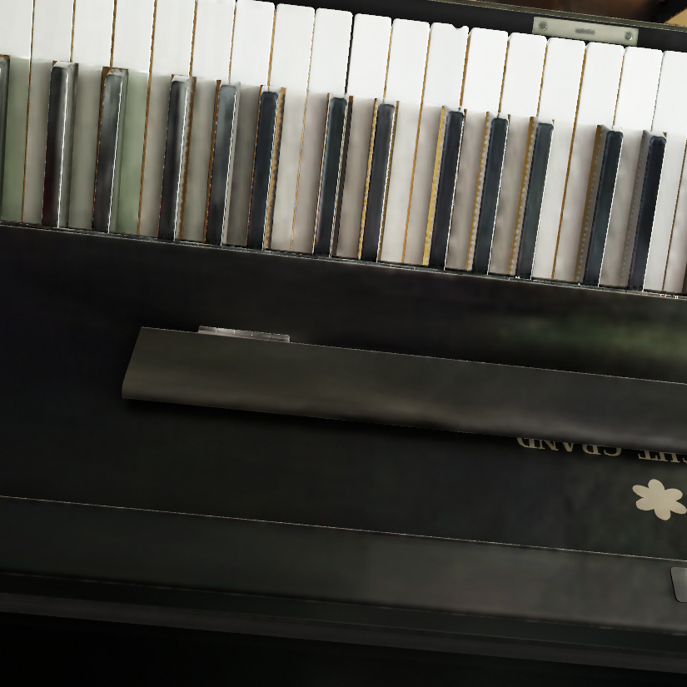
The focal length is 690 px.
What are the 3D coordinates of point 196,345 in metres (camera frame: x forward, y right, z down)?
(0.305, -0.065, 0.000)

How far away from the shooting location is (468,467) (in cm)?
29.2

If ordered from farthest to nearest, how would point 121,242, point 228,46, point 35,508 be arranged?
point 228,46, point 121,242, point 35,508

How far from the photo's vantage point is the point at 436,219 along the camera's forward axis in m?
0.416

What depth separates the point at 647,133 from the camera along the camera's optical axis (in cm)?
41.6

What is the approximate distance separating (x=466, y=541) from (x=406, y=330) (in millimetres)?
131

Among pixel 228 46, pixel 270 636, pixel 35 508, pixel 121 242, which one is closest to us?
pixel 35 508

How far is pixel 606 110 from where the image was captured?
41.7 centimetres

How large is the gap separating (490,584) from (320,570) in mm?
52

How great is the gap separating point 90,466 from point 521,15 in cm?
36.5

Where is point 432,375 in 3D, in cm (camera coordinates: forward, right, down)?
(30.7, 3.9, 1.4)

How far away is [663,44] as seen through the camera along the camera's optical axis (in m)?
0.431

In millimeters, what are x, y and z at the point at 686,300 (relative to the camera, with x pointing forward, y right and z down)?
(363, 181, -23)

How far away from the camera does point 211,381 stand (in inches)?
11.58

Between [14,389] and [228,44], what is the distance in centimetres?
23.9

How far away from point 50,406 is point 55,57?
0.767ft

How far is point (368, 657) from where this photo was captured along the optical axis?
0.921 ft

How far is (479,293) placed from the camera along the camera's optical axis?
351 millimetres

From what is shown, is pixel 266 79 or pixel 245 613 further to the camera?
pixel 266 79

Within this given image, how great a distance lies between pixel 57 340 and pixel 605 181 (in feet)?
1.047

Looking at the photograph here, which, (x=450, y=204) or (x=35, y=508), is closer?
(x=35, y=508)

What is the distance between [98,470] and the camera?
276mm

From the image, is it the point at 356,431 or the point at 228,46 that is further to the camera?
the point at 228,46
